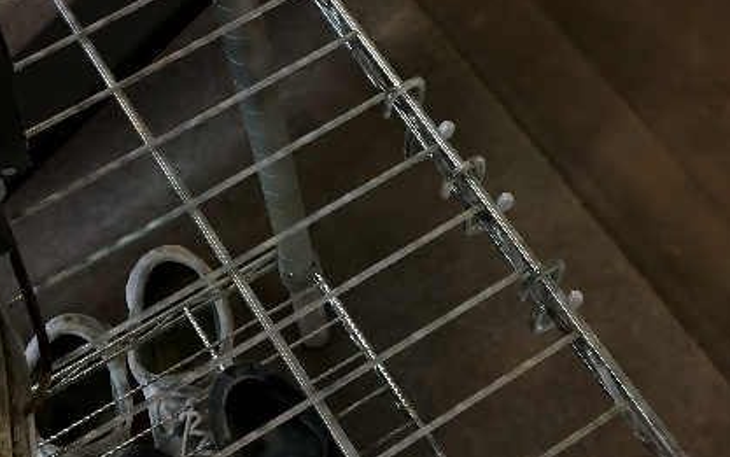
> Need depth of pixel (114, 309) from the camera. Give it in centimetres.
Around 111.9 centimetres.
> Tell me the distance from the viewpoint to pixel (576, 296). Give it in centimetres.
Approximately 53.7 centimetres.
> Distance between pixel (84, 79) and pixel (704, 258) please
Give it in centimetres.
That's roughly 52.4 centimetres.
> Pixel (317, 116) and pixel (576, 296): distance (centimetres)?
It comes to 67.2 centimetres.
> What's the distance from my viewpoint to pixel (464, 419) (centimetres)?
It's 106.6 centimetres away.
> What is the depth value of pixel (84, 79) (centimetres)?
Depth: 107.2 centimetres.
